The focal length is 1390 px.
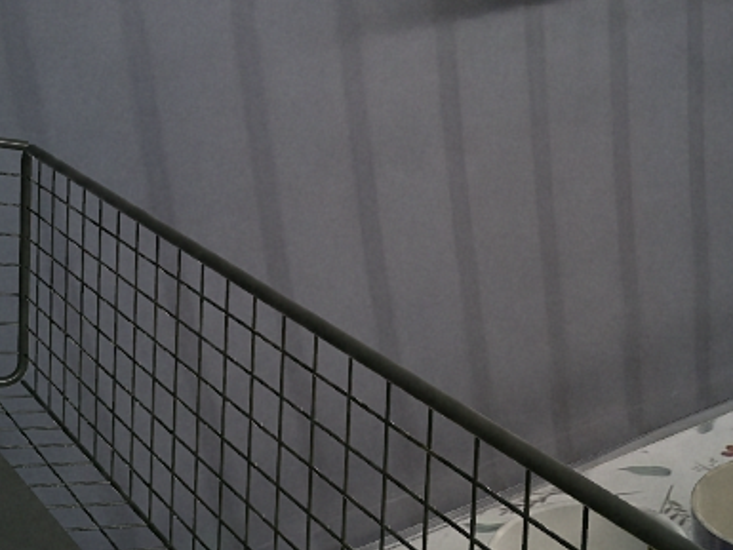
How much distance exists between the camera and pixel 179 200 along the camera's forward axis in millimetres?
700

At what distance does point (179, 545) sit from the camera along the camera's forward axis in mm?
744

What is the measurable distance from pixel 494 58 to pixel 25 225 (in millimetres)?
411

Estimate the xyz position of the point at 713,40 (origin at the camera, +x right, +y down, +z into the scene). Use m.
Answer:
(0.209, -0.141, 0.837)

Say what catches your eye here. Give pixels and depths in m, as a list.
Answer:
- black wire basket (497, 436): 0.200 m

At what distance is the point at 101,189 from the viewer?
34.7cm

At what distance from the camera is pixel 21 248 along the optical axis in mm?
408

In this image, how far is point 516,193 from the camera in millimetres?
799

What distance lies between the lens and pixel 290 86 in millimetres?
712

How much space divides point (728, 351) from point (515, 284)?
179 millimetres

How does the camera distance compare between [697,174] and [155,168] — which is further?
[697,174]

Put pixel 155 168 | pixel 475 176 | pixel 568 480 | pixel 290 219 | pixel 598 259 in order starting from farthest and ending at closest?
1. pixel 598 259
2. pixel 475 176
3. pixel 290 219
4. pixel 155 168
5. pixel 568 480

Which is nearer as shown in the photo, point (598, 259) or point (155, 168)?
point (155, 168)

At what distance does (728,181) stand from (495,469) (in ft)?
0.769

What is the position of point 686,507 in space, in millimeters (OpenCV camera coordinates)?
(178, 130, 771)

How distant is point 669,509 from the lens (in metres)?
0.772

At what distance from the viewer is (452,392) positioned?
80.9cm

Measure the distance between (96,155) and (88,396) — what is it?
123 millimetres
